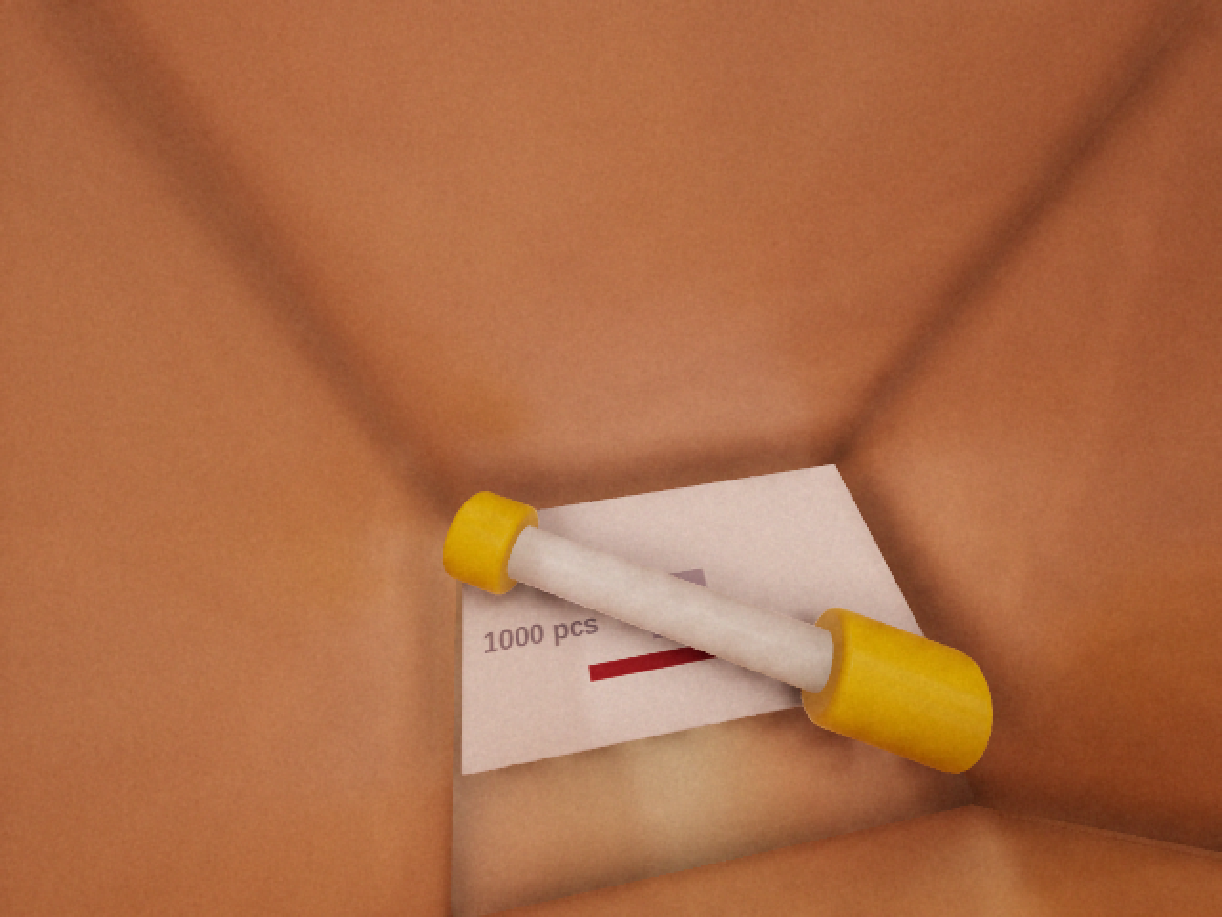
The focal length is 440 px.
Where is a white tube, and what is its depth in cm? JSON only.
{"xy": [900, 692], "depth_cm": 4.8}
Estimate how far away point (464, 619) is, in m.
0.066
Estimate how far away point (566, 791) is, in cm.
6.7
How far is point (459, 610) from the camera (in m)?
0.081
